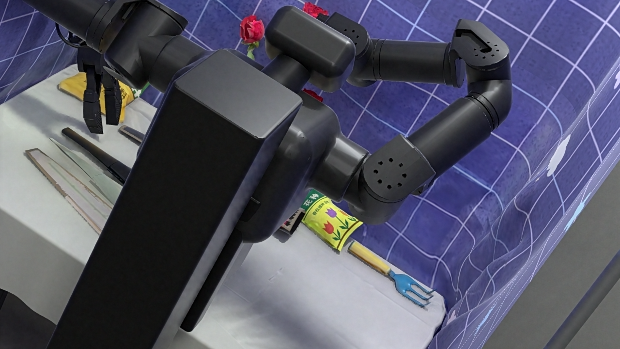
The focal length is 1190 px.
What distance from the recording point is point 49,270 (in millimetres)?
2211

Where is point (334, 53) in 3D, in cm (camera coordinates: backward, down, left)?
(-190.6, -19.5, -3.9)

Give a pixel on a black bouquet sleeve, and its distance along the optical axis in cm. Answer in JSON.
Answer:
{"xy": [120, 167], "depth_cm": 245.0}

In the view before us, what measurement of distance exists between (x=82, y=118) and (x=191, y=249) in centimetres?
94.1

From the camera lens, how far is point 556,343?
153.4 centimetres

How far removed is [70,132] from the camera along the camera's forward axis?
2.479m

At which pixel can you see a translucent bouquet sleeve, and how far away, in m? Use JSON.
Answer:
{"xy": [106, 183], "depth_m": 2.384}

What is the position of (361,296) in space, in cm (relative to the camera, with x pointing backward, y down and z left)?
(-250.2, 25.7, -10.9)

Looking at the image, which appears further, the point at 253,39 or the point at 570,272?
the point at 570,272

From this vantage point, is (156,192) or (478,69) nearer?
(156,192)

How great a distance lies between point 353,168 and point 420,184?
110 millimetres

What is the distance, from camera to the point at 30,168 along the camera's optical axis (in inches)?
91.79

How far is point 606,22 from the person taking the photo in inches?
90.55

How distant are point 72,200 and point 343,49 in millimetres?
694

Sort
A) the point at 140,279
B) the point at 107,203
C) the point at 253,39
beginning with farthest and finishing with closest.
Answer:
the point at 253,39 → the point at 107,203 → the point at 140,279

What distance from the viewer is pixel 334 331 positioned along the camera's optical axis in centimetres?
236.1

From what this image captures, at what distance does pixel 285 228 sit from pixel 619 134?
799 millimetres

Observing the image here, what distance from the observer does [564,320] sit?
2947mm

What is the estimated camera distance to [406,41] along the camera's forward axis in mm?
2128
